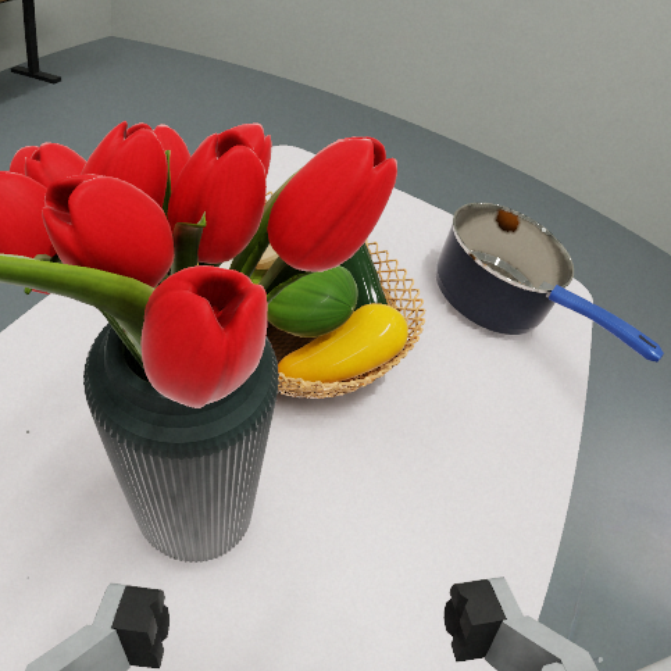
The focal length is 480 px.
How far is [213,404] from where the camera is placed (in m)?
0.188

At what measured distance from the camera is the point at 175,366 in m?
0.101

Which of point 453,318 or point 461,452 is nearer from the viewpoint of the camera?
point 461,452

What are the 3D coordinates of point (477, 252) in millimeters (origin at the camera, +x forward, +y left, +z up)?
(661, -206, 118)

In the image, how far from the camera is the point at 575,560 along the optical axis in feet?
3.804

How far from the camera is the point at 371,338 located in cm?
42.6

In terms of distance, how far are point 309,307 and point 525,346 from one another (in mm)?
306

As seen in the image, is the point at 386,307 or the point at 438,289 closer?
the point at 386,307

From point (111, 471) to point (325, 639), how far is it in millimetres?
219

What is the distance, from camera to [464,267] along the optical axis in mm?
532

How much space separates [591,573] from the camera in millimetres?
1138

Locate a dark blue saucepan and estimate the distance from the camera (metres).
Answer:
(500, 236), 0.640 metres

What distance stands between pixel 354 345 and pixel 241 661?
0.280 meters

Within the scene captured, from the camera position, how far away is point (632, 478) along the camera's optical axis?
138.6 centimetres

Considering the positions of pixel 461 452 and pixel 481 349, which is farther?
pixel 481 349

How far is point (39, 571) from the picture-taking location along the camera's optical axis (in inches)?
11.20

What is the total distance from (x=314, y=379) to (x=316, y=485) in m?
0.095

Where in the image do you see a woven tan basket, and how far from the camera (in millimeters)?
(291, 385), 398 millimeters

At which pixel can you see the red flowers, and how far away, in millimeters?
(147, 236), 120 millimeters

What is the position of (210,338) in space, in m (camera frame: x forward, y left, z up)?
(0.094, 0.025, -0.001)
